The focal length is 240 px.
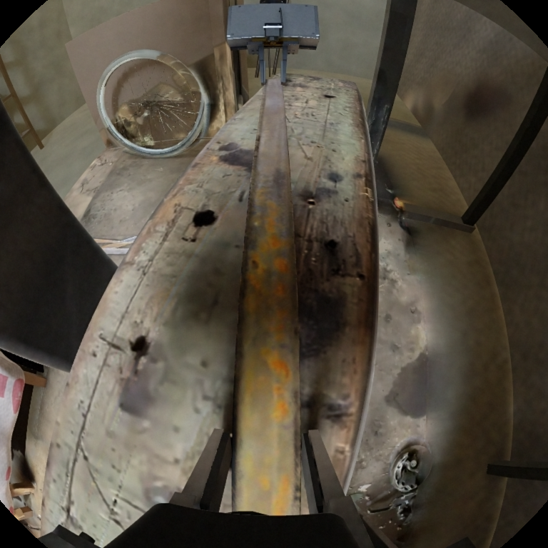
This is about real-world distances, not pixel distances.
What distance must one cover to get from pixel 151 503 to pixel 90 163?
6.028 ft

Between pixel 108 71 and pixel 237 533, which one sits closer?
pixel 237 533

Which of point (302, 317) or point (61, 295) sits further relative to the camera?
point (61, 295)

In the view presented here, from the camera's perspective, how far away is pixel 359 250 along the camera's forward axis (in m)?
0.148

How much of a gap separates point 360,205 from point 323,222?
0.036 meters

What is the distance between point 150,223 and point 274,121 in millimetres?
176

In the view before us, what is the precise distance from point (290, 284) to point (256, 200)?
70mm

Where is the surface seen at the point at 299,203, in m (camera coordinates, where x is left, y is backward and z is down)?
(-0.018, -0.169, -0.050)

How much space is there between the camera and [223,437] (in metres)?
0.084

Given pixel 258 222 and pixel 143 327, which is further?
pixel 258 222

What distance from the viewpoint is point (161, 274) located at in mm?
139

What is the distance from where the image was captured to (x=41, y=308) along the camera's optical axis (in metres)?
0.155

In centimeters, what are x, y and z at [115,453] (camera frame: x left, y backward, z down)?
(8.2, -8.4, 9.3)

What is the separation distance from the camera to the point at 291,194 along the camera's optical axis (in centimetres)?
16.9

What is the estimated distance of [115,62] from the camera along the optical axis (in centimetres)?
61.6

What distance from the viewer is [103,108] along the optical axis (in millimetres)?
832

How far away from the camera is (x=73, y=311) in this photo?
20.2cm
